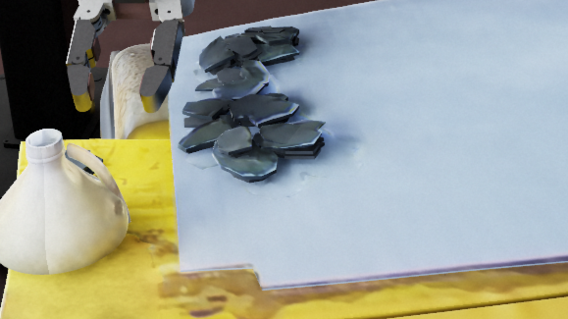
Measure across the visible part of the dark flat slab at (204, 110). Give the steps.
Real size ≈ 5.3 cm
Edges: (182, 110), (222, 110)
Size in pixels = 222 - 182 = 40 px
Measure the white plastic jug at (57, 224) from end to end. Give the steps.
Real size ≈ 15.0 cm
Edges: (35, 274), (91, 153)
Size in pixels = √((91 - 35)² + (274 - 153)²) = 133 px
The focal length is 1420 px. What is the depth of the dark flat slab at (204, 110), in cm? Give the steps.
Depth = focal length × real size / size in pixels = 1420 × 5.3 / 40 = 188.2 cm
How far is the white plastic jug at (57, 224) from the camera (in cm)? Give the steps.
Depth = focal length × real size / size in pixels = 1420 × 15.0 / 133 = 160.2 cm
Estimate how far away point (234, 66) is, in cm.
195.3
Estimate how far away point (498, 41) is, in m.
1.891
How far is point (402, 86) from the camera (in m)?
1.841
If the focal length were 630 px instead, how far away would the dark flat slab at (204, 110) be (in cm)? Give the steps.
Depth = focal length × real size / size in pixels = 630 × 5.3 / 40 = 83.5 cm
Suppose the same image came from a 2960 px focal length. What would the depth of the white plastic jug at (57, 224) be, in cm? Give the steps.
Depth = focal length × real size / size in pixels = 2960 × 15.0 / 133 = 333.8 cm
